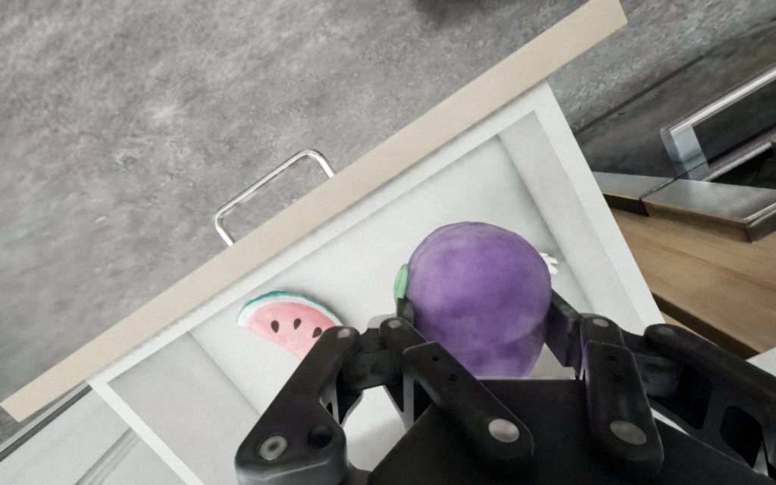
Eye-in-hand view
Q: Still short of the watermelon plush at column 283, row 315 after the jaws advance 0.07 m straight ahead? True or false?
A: true
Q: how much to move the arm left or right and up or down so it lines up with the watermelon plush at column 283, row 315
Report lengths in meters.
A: 0.139 left, 0.066 down
